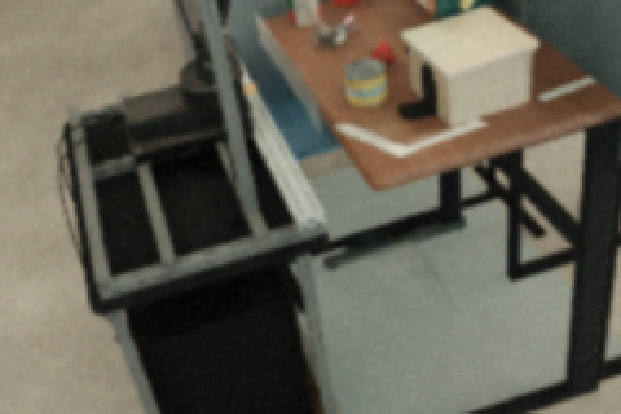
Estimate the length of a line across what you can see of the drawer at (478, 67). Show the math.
Physical span ≈ 18.0 cm
Edge pixels: (409, 65), (529, 69)
Span in the image = √((529 − 409)² + (69 − 65)²) = 120 px
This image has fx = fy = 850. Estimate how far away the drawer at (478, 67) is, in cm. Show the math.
Distance from the camera = focal length × physical span ÷ span in the image = 850 × 18.0 ÷ 120 = 127.5 cm
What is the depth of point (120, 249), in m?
1.247
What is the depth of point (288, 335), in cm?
135.7
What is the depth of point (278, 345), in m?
1.364
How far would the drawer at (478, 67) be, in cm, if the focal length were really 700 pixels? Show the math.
Distance from the camera = focal length × physical span ÷ span in the image = 700 × 18.0 ÷ 120 = 105.0 cm
